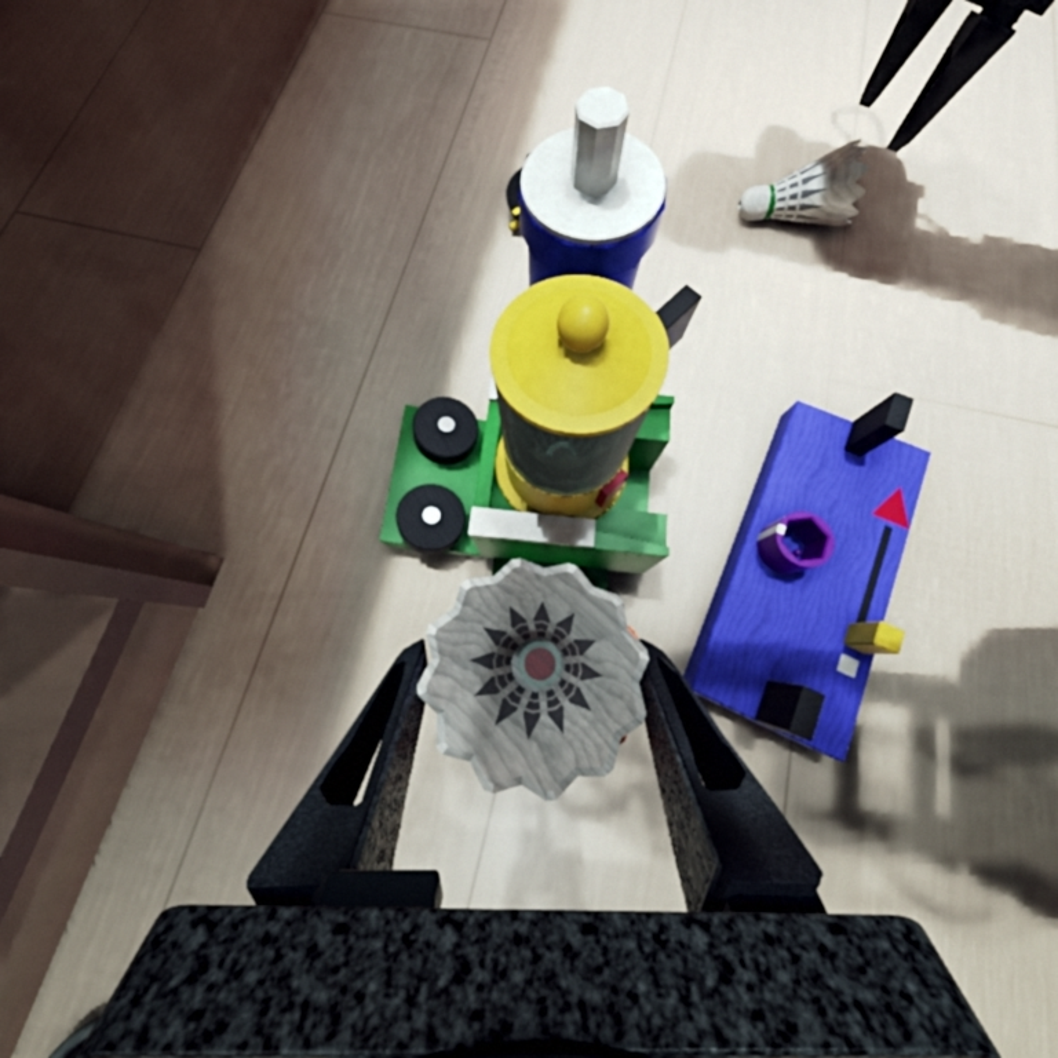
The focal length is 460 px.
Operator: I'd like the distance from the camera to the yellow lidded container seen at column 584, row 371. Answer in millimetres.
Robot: 180mm
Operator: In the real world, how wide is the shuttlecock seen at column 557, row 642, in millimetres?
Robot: 61mm
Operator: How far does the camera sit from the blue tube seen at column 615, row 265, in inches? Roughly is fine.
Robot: 10in
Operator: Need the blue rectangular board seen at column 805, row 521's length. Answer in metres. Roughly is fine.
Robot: 0.24m
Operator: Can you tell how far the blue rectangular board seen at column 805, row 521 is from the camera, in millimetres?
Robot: 319mm
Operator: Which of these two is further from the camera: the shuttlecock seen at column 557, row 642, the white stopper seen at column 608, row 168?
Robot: the white stopper
